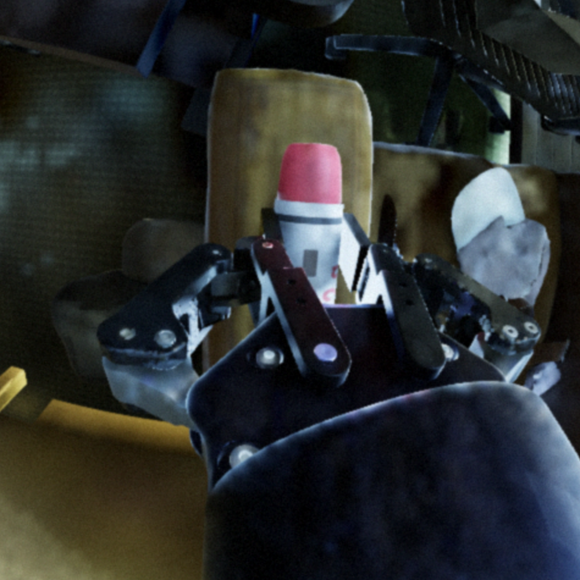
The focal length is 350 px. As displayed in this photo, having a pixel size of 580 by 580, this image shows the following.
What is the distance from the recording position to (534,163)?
71.0 cm

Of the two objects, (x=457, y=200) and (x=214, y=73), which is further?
(x=214, y=73)

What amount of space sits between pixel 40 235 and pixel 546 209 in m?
1.230

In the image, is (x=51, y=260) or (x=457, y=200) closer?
(x=457, y=200)

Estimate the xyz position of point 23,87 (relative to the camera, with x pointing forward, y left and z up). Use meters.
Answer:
(0.654, 0.762, 0.556)

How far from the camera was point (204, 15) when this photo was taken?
23.80 inches

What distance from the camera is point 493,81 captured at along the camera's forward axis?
42.4cm

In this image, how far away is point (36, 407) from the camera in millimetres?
941

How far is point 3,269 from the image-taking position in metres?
0.797

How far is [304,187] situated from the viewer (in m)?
0.144

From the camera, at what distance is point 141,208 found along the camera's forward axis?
0.818 m

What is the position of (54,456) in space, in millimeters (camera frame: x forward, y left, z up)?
(671, 574, -450)

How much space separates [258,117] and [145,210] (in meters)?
0.735

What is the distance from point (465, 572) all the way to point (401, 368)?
2.41 inches

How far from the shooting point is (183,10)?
0.592 m

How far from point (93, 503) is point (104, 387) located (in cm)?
43.0

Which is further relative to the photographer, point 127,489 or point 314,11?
point 127,489

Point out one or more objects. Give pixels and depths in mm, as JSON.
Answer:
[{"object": "grey white cloth", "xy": [487, 248], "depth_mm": 441}, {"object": "black office chair", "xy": [468, 56], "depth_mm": 396}, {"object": "cardboard box", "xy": [539, 28], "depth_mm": 308}]
